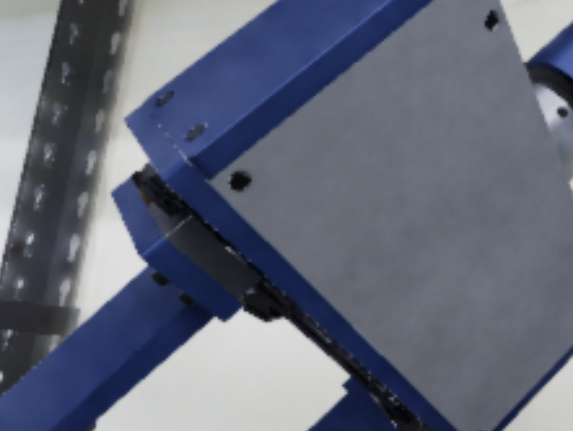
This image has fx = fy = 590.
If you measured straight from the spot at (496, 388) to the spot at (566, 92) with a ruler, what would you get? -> 10.3 cm
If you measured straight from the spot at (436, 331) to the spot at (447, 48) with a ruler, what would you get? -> 8.1 cm
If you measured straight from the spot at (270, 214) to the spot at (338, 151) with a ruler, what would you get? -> 2.0 cm
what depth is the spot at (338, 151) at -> 13.2 cm
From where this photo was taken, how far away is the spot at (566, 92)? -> 17.3 cm
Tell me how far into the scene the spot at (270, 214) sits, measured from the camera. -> 13.3 cm
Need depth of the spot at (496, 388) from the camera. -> 19.0 cm
